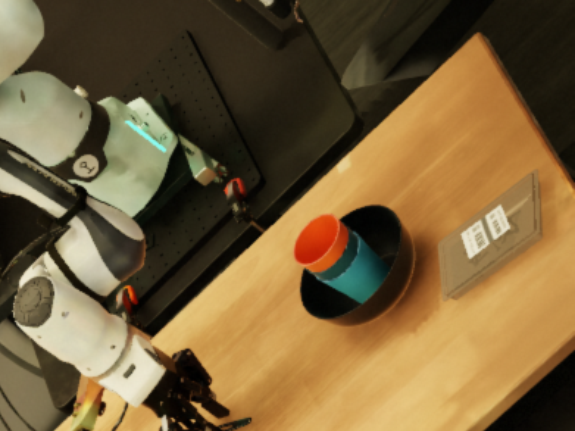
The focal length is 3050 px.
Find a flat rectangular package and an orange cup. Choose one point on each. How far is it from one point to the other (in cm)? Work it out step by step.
Flat rectangular package: at (509, 222), depth ≈ 383.1 cm
Orange cup: at (322, 239), depth ≈ 395.7 cm
Difference across the image ≈ 23.0 cm
Depth difference = 395.7 - 383.1 = 12.6 cm
Straight-line distance = √(difference across the image² + depth difference²) = √(23.0² + 12.6²) = 26.2 cm
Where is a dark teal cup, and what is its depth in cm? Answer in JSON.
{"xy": [353, 246], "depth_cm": 390.6}
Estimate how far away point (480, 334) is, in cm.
379.9
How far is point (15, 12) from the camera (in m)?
4.16
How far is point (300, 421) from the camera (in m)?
3.97
